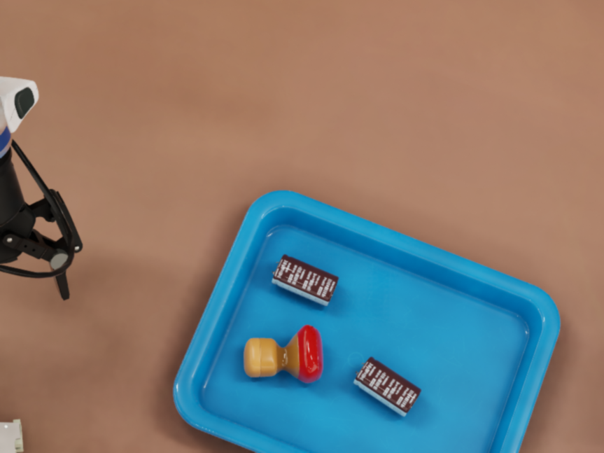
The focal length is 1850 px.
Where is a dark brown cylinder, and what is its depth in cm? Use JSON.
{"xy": [372, 373], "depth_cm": 181.4}
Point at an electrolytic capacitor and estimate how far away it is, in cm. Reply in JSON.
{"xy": [324, 288], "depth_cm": 184.3}
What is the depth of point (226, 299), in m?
1.825
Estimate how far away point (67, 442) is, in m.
1.788
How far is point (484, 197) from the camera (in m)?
1.941
